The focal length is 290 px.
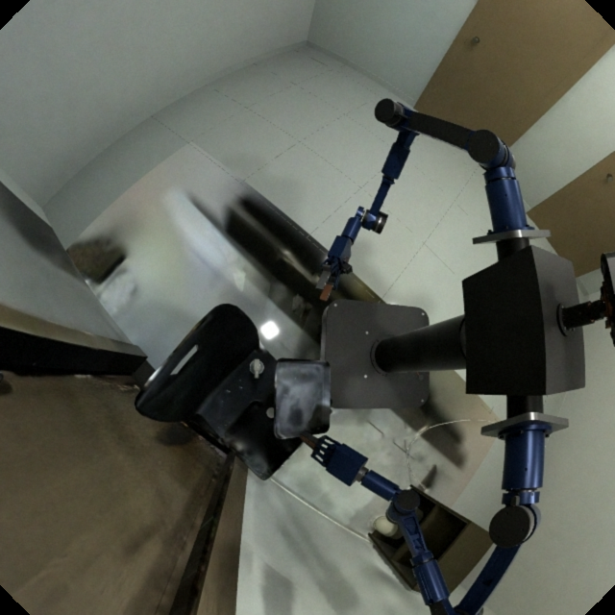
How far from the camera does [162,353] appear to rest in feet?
4.74

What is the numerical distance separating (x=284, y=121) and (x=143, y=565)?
2.59 m

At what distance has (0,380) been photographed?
373 mm

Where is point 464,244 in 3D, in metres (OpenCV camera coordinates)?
(1.227, -0.491, 1.961)

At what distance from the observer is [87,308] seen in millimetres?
1148

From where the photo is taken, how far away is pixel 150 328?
146.1 centimetres

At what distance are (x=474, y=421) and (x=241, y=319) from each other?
68.98 inches

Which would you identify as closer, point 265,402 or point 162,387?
point 162,387

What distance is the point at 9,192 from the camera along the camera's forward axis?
910 mm

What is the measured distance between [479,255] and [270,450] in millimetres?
2036

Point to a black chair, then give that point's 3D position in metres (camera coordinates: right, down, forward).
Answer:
[201, 392], at (-0.377, 0.302, 0.936)

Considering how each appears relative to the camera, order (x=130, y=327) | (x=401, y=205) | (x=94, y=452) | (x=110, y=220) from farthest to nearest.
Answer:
(x=401, y=205), (x=110, y=220), (x=130, y=327), (x=94, y=452)

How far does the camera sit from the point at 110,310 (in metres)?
1.43

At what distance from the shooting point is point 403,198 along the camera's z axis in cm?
195.0

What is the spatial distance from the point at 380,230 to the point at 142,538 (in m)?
1.09

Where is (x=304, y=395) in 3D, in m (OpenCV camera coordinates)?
(-0.010, 0.251, 0.788)

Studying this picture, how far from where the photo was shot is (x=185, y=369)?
0.77m

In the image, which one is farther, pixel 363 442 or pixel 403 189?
pixel 403 189

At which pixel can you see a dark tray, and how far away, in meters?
(305, 383), 0.799 meters
